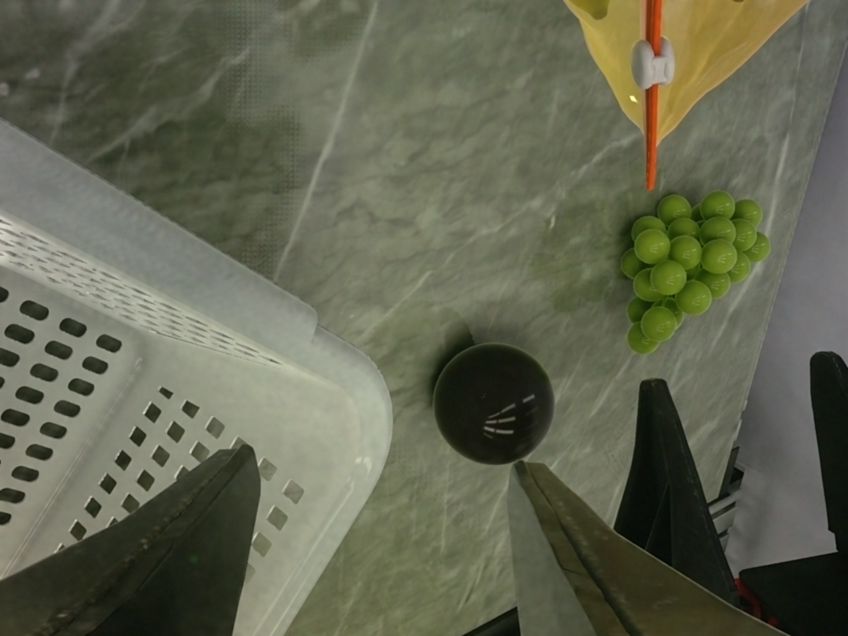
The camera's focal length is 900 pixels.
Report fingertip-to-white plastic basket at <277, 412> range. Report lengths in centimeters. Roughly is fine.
18 centimetres
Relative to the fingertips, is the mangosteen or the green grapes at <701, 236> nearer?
The mangosteen
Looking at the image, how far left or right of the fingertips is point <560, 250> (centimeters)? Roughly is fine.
Right by 8 centimetres
